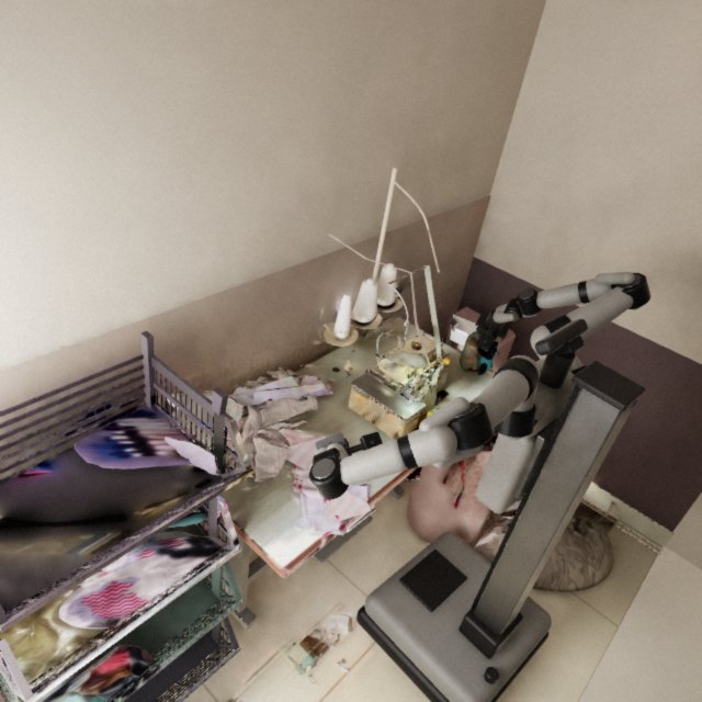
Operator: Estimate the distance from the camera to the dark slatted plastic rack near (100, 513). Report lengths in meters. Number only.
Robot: 1.23
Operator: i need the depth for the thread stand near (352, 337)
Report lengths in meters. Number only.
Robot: 1.91
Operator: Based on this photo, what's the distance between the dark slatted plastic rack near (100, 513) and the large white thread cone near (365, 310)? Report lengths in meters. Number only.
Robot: 1.04
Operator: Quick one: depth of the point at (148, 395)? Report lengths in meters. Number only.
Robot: 1.44
